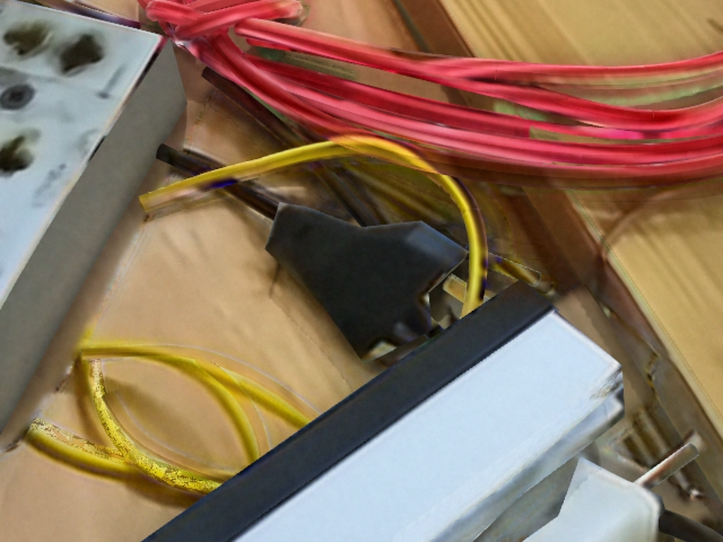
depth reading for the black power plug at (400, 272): 195 mm.
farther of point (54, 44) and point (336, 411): Point (54, 44).
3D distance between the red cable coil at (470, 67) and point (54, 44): 107 mm.
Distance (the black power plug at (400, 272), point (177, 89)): 83 mm.
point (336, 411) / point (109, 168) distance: 88 mm.
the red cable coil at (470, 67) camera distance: 202 mm.
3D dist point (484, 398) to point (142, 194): 111 mm.
